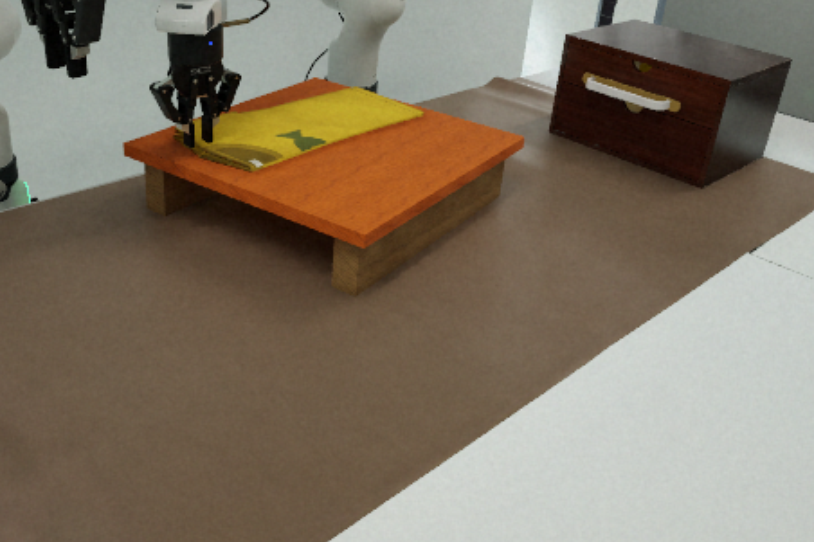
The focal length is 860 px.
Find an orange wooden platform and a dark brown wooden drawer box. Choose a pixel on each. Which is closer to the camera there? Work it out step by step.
Orange wooden platform: at (389, 200), depth ≈ 116.4 cm
Dark brown wooden drawer box: at (688, 108), depth ≈ 153.9 cm
Depths: 116.4 < 153.9
Closer to the camera: orange wooden platform
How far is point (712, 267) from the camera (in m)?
1.277
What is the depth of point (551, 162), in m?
1.614
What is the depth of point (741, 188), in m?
1.583
